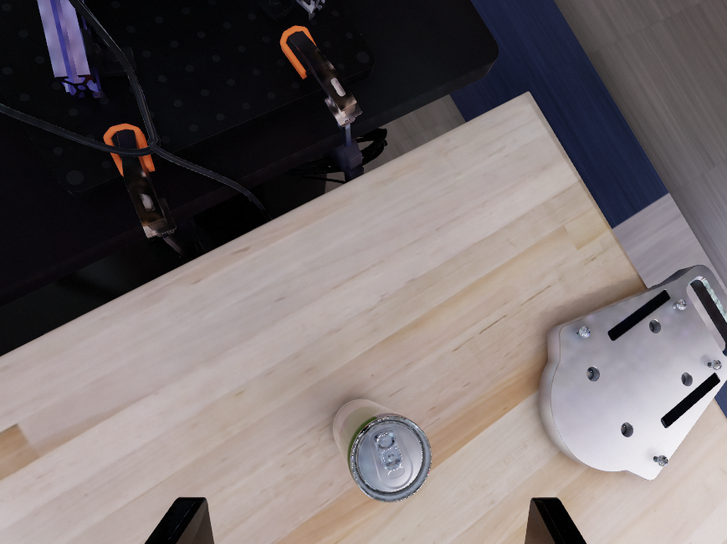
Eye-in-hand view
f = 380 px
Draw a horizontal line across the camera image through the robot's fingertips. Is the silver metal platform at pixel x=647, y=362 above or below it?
above

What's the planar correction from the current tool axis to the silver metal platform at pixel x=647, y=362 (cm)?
right by 29.5 cm, down by 8.4 cm

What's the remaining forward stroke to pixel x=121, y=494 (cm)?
approx. 16.5 cm

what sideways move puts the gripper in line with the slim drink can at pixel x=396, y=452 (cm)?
right by 1.2 cm

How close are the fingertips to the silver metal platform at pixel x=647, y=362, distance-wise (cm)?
approx. 42.1 cm

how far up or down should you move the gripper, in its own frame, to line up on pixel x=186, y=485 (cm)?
down by 15.1 cm

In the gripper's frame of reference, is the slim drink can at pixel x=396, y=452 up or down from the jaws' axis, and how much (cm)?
down by 6.6 cm

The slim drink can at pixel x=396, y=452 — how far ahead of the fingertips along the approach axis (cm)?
approx. 10.7 cm

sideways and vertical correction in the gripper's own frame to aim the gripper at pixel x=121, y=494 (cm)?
left by 21.5 cm, down by 15.0 cm

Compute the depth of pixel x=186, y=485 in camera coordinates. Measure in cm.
approx. 32.8 cm

